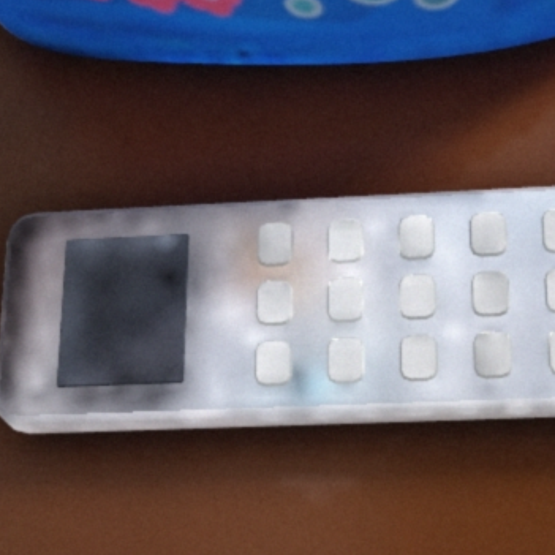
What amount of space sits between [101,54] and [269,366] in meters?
0.088

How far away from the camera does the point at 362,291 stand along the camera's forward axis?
28.1cm

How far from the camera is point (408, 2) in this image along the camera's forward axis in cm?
29.1

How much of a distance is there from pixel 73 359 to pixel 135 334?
0.041ft

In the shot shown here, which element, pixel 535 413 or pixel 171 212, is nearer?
pixel 535 413

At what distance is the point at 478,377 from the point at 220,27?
9.1cm

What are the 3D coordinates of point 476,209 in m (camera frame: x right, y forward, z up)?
(0.038, 0.284, 0.013)

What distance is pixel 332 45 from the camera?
0.308m

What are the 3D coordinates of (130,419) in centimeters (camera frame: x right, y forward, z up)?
(-2.7, 28.0, -2.7)

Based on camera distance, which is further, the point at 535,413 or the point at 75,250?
the point at 75,250

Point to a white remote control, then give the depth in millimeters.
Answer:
(250, 275), 286 millimeters

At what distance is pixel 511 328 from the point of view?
0.274 metres

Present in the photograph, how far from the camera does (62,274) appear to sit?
29.3 centimetres

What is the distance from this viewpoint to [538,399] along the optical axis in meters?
0.269

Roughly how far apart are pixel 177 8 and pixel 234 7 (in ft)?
0.041

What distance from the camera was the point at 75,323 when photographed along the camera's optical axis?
0.288 metres

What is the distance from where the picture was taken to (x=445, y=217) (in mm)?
285
